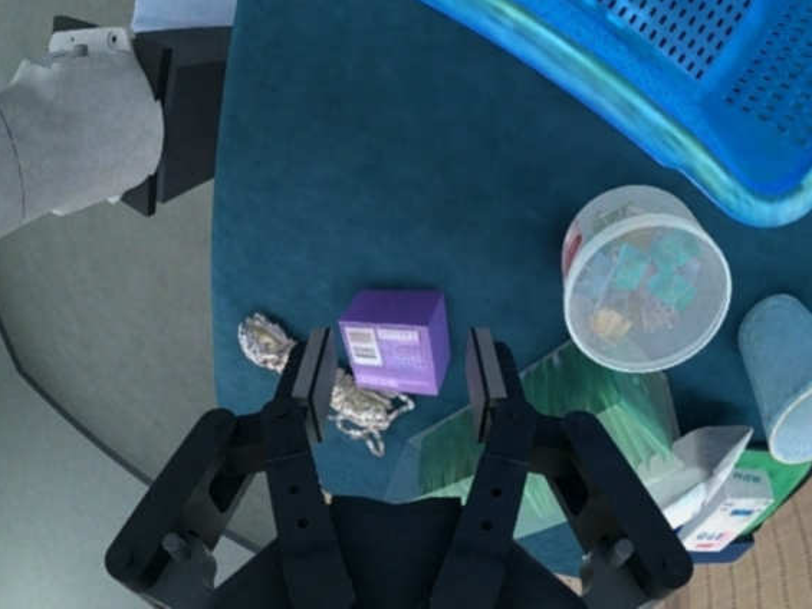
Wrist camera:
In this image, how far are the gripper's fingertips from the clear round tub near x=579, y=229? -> About 0.149 meters.
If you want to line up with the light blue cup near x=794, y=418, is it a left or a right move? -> Right.
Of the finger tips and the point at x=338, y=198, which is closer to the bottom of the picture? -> The finger tips.
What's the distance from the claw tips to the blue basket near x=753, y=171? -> About 0.175 meters.
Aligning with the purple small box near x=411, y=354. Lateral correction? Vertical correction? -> Right 0.005 meters, down 0.099 meters.
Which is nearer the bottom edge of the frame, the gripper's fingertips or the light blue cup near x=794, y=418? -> The light blue cup near x=794, y=418.
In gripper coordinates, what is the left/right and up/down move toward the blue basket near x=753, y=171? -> Right 0.158 meters, up 0.068 meters.
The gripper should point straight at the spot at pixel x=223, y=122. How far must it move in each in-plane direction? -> Left 0.148 meters, up 0.051 meters.
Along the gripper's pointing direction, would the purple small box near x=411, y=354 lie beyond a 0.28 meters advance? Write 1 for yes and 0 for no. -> 0
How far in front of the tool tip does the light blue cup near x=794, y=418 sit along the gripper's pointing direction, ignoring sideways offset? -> About 0.009 meters.
